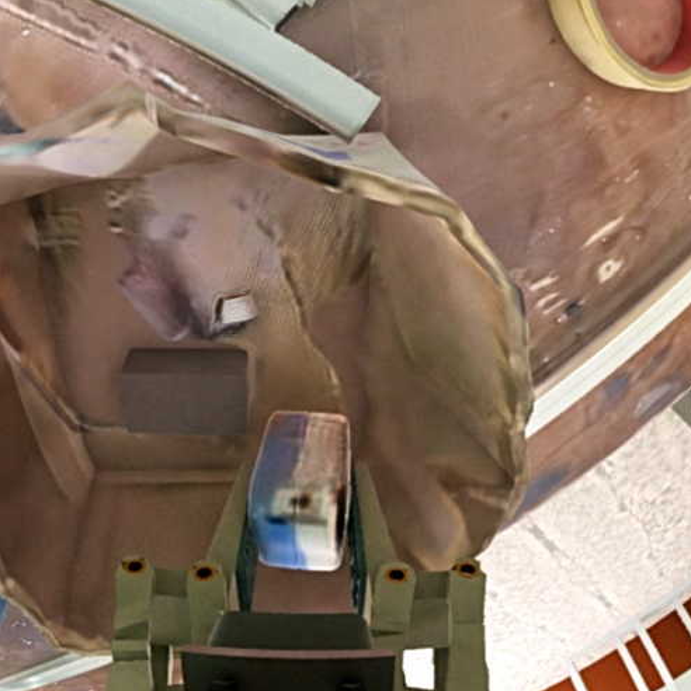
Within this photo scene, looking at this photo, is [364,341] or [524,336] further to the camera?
[364,341]

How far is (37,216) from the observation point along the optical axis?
0.600ft

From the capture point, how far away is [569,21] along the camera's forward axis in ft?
0.547

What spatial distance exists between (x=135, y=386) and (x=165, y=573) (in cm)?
10.3

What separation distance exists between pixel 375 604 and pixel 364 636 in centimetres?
5.0

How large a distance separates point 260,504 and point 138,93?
0.109 m

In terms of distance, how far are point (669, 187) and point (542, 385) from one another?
0.417ft

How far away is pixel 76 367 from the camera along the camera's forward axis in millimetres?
219

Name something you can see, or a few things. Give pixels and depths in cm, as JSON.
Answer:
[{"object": "small blue-white block", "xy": [284, 497], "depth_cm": 13.8}, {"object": "long white strip", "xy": [555, 402], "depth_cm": 26.0}, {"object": "metal profile", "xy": [301, 94], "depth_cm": 14.5}]

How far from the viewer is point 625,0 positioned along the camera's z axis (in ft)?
0.568

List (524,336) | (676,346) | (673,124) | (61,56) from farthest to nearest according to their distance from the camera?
(676,346)
(673,124)
(61,56)
(524,336)

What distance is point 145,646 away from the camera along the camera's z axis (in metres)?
0.091

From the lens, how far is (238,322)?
8.66 inches

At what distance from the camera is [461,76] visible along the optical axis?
0.608 ft

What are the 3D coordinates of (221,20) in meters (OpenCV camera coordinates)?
(-0.037, -0.099, 0.130)

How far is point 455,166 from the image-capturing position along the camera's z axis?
0.204 metres

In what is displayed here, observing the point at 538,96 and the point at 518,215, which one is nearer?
the point at 538,96

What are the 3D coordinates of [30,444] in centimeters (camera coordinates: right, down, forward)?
(-12.8, 4.3, 17.9)
